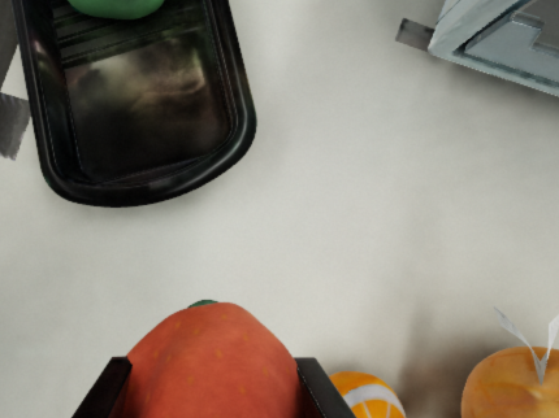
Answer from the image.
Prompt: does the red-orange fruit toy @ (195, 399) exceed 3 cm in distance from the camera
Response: yes

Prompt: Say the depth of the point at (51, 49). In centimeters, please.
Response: around 19.6 cm

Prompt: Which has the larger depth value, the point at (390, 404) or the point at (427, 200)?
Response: the point at (427, 200)

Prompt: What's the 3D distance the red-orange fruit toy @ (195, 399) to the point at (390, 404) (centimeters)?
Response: around 17.5 cm

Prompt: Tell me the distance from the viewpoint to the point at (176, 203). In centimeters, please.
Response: around 21.8 cm

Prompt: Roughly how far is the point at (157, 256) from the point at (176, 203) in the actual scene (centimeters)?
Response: around 4.2 cm

